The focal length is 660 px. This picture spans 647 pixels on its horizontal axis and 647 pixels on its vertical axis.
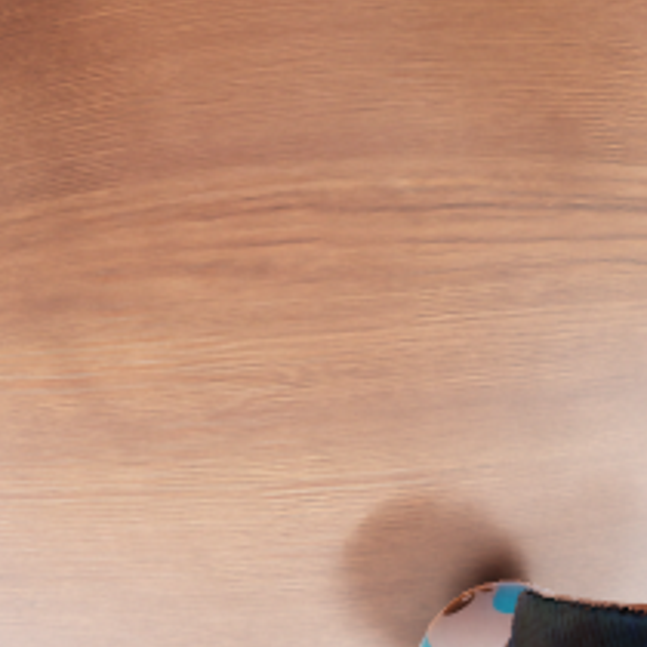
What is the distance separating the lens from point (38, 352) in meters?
0.208

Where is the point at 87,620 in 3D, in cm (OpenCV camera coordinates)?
(-8.2, 10.8, 21.1)

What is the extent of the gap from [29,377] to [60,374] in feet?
0.037

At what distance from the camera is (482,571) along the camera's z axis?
0.222 m

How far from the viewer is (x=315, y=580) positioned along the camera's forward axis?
0.712ft

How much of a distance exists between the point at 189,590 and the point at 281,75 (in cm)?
17.9

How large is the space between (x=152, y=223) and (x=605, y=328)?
0.161m

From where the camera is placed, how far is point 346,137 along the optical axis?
8.46 inches

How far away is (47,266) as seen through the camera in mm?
208

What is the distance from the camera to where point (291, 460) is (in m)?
0.215

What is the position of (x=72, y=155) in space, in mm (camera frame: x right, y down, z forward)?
(-83, -58, 208)

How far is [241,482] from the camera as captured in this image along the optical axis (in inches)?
8.44

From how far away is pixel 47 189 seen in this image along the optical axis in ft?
0.680

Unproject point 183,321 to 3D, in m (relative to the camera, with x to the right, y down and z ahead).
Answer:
(-0.045, -0.001, 0.212)

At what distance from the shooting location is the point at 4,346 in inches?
8.15
